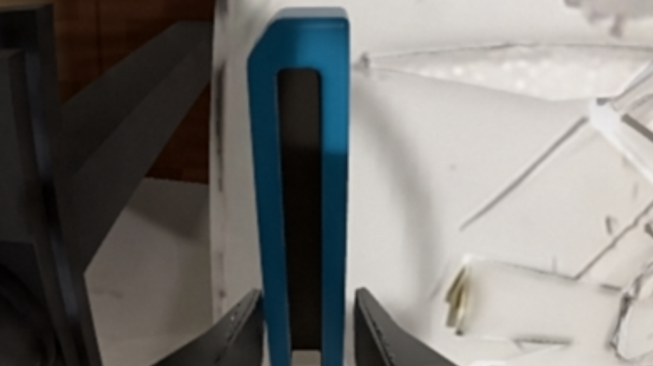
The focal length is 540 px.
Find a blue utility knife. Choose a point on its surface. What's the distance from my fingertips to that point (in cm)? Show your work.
Where the fingertips would meet: pixel (306, 282), depth ≈ 14.4 cm
Blue utility knife: pixel (311, 177), depth ≈ 11.7 cm
Ahead = object depth − fingertip depth = 11.7 − 14.4 = -2.7 cm
Right of the fingertips ≈ 0.1 cm
Down from the fingertips ≈ -2.4 cm
Total distance = √(ahead² + right² + down²) = √((-2.7)² + 0.1² + (-2.4)²) = 3.6 cm
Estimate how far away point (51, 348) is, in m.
0.19
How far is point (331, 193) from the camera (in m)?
0.12
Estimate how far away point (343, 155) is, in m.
0.11
